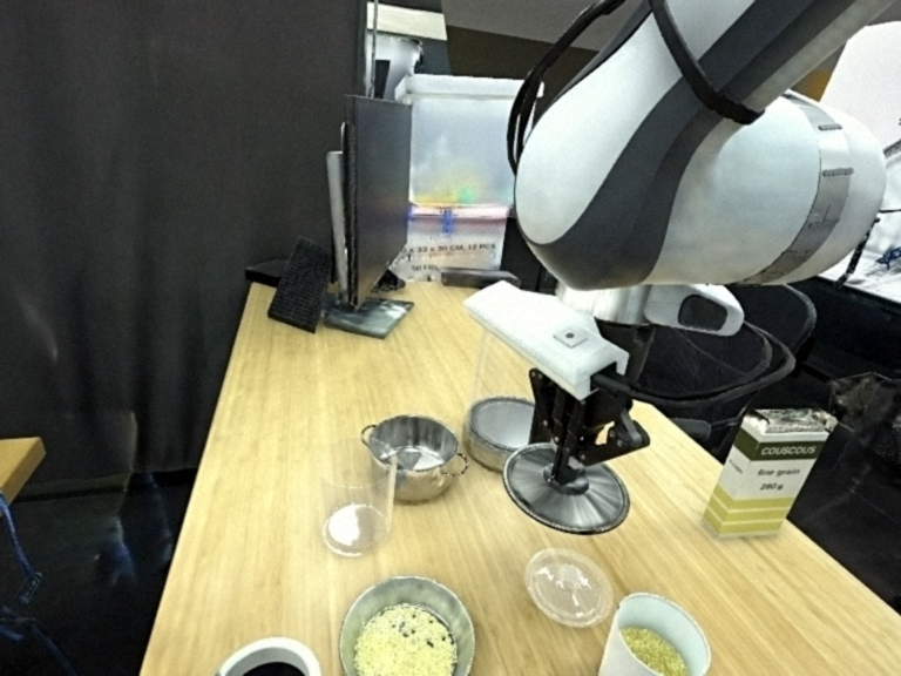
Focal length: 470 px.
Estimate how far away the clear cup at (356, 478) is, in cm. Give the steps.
Actual span: about 12.9 cm
Edge pixels: (356, 436), (356, 557)
Span in the image = 557 - 436 = 121 px
Distance from the camera = focal length * actual span / span in the image = 470 * 12.9 / 121 = 50.1 cm
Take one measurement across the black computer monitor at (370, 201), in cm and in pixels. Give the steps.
Actual span: about 47.7 cm
Edge pixels: (366, 336), (374, 98)
Span in the image = sqrt((374 - 366)^2 + (336 - 98)^2) = 238 px
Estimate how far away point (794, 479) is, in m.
0.561
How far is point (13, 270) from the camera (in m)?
1.207
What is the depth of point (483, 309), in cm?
35.0
